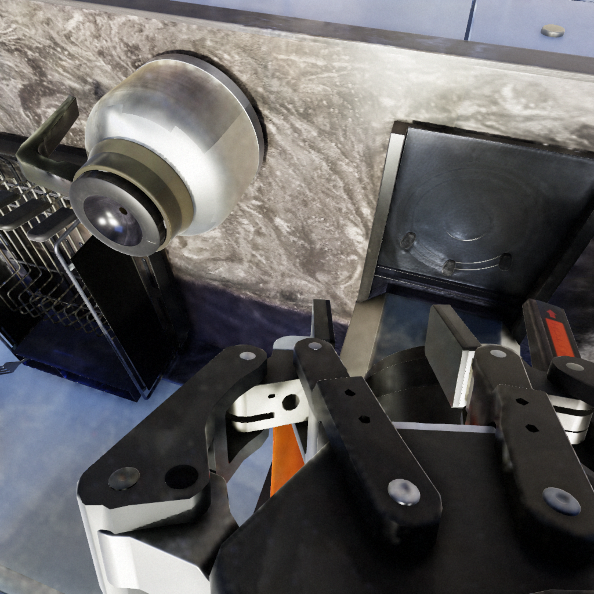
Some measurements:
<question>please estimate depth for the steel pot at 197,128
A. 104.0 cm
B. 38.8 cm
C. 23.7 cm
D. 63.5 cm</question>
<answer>B.</answer>
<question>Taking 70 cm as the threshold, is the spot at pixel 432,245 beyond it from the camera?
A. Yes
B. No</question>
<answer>B.</answer>
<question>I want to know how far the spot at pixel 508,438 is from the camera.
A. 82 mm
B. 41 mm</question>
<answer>A.</answer>
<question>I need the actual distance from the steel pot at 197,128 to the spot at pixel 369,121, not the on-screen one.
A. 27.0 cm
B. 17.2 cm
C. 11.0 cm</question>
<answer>B.</answer>
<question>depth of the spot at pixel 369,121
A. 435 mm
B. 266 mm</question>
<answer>A.</answer>
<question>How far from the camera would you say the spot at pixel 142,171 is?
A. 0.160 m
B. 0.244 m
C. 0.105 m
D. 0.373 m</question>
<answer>D.</answer>
